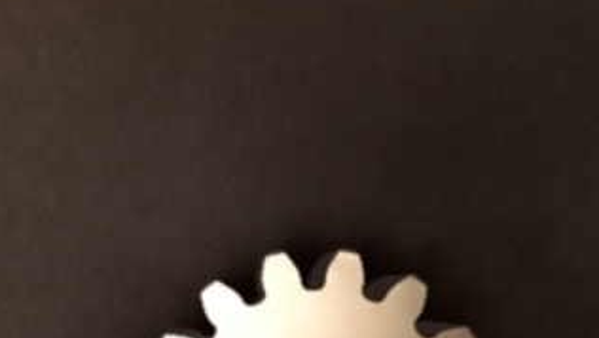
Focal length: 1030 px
Question: What distance separates point (235, 145) from the camera?
Answer: 14.7 centimeters.

Question: Tell me the distance from the viewpoint to point (304, 37).
Answer: 15.0 centimeters.

Question: If you stretched a string from point (186, 112) straight to point (300, 105), how long would it be?
Answer: 1.6 centimeters.

Question: At what distance from the camera does point (241, 283) appear?
Answer: 14.5 centimeters.

Question: What's the spatial distance between point (188, 95) and point (241, 283)?
Answer: 2.8 centimeters.

